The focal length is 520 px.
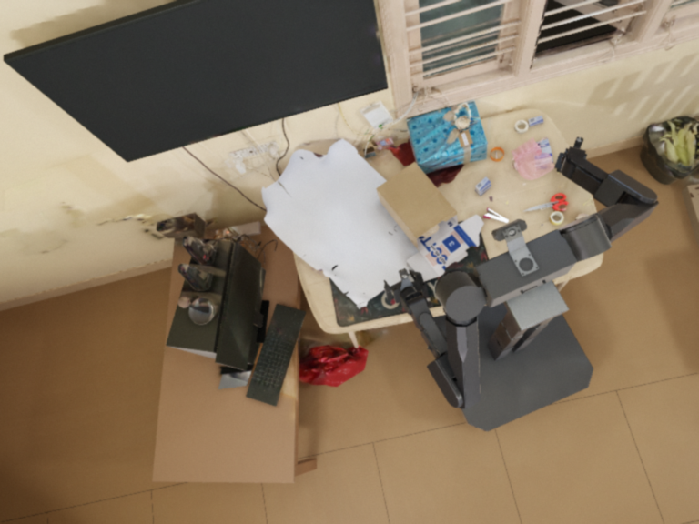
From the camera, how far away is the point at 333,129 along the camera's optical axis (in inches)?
83.37

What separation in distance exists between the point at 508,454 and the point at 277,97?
1.937 metres

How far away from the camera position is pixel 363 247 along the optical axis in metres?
2.128

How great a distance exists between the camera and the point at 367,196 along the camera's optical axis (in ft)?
7.179

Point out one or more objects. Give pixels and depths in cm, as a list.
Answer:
- blue gift box (431, 153): 207.0 cm
- white sheet (326, 211): 217.8 cm
- computer monitor (237, 349): 212.6 cm
- round shiny container (202, 309): 202.1 cm
- computer keyboard (258, 387): 234.0 cm
- black bin (663, 143): 264.7 cm

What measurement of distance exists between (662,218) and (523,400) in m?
1.241

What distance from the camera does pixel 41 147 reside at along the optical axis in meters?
1.856

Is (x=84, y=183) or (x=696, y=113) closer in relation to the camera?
(x=84, y=183)

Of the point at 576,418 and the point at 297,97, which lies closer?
the point at 297,97

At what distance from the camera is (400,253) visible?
208.9cm

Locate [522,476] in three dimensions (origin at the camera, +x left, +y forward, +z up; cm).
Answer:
(-81.7, 246.9, -101.0)

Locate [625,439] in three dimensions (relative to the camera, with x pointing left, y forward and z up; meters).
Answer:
(-1.286, 2.439, -0.828)

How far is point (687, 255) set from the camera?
262.8cm

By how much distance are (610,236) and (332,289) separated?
102.8 cm

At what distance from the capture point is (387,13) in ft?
5.195

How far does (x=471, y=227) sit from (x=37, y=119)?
1.584m

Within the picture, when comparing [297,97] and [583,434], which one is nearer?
[297,97]

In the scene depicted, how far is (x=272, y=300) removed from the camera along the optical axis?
246.9 centimetres
